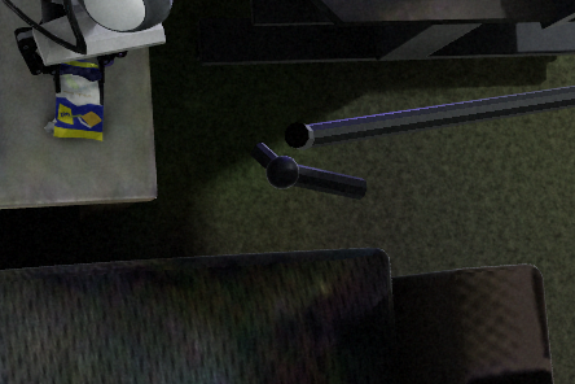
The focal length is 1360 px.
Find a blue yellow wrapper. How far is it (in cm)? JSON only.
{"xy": [78, 92], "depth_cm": 163.8}
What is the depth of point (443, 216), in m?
2.251
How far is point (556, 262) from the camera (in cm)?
228.4
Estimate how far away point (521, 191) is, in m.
2.289
